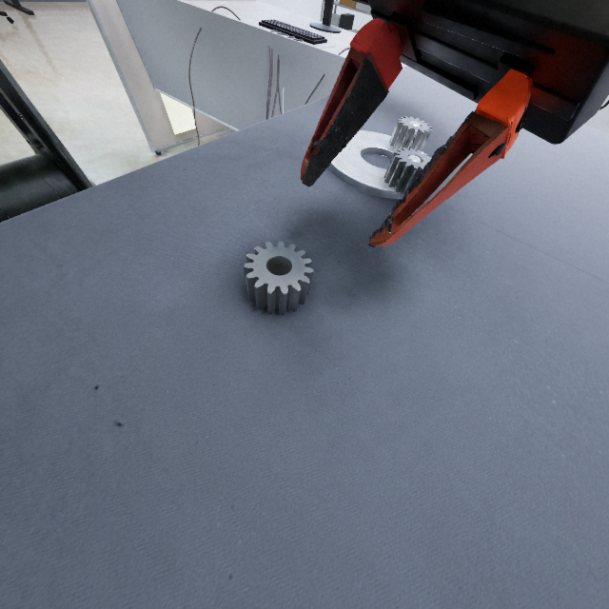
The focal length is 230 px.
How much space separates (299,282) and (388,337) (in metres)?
0.07

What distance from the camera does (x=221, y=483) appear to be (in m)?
0.10

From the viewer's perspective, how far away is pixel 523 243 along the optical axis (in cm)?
22.6

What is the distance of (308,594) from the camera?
3.39 inches

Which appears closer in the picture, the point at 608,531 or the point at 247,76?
the point at 608,531

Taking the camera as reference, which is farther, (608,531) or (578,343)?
(578,343)

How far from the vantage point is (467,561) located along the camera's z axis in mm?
97

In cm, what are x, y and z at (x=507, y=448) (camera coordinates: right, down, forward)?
(11.0, 7.8, 12.2)

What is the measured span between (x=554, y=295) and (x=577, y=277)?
0.05m

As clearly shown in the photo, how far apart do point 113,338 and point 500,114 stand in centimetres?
19.9

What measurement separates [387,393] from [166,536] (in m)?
0.12

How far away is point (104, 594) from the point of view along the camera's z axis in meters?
0.08

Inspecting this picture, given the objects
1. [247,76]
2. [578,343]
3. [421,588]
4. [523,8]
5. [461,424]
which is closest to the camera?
[523,8]

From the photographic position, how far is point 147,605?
80 mm

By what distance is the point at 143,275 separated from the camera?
0.15 meters

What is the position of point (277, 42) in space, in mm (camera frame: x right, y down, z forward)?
(-107, -1039, 896)

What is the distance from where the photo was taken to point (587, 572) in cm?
10.0

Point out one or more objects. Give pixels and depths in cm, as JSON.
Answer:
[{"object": "keyboard", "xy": [289, 29], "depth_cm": 117.3}, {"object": "silver gear", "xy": [269, 275], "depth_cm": 13.2}]
